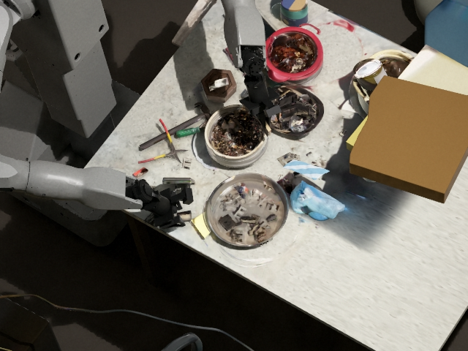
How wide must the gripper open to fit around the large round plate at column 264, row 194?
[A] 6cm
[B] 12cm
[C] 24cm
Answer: [C] 24cm
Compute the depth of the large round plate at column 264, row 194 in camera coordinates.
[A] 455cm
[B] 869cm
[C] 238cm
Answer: [A] 455cm
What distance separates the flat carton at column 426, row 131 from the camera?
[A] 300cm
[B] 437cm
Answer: [B] 437cm
